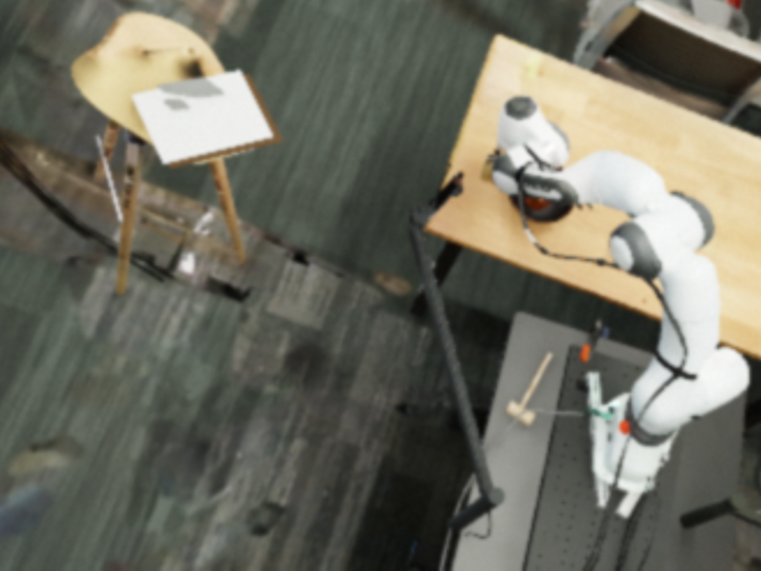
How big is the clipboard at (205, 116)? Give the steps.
Actual size ≈ 27.3 cm
Opposite edges: (148, 130), (263, 103)
Apparent size = sqrt((263 - 148)^2 + (130 - 103)^2) = 118 px
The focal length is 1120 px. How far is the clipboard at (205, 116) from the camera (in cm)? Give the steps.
Distance = focal length * actual size / apparent size = 1120 * 27.3 / 118 = 259.1 cm
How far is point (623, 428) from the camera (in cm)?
242.4
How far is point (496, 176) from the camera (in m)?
2.416
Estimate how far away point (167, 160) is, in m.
2.553
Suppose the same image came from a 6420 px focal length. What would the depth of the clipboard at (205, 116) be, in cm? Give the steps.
Distance = focal length * actual size / apparent size = 6420 * 27.3 / 118 = 1485.3 cm
